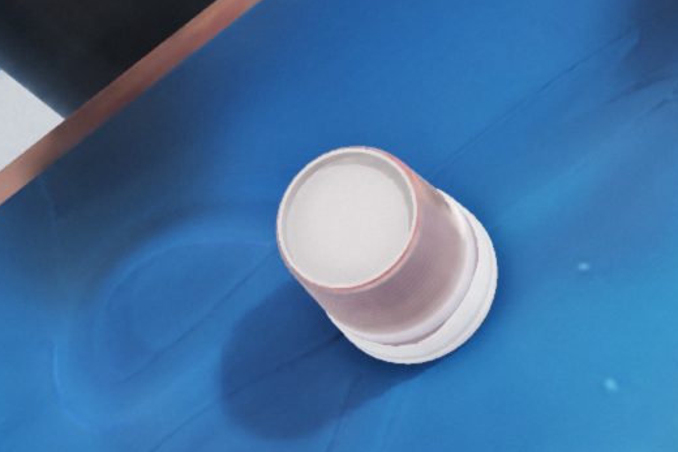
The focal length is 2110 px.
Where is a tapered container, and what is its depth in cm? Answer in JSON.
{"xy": [389, 285], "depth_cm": 66.9}
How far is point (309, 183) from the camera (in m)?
0.691
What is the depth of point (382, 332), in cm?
69.9
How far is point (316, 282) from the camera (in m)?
0.672
